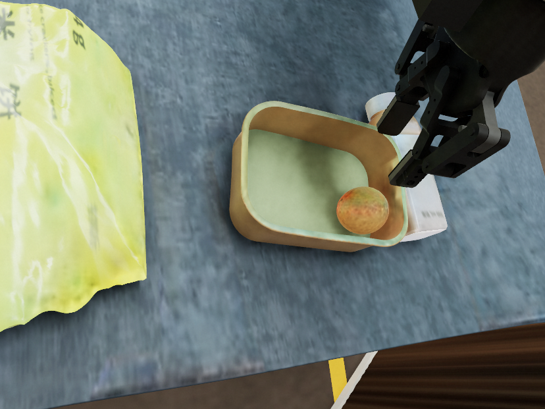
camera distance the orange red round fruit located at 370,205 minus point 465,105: 13.1 centimetres
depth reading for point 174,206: 40.4 centimetres
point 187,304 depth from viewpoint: 38.2 centimetres
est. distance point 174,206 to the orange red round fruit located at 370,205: 17.5 centimetres
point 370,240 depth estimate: 41.2 centimetres
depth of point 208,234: 40.8 centimetres
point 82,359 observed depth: 34.0 centimetres
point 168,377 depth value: 35.9 centimetres
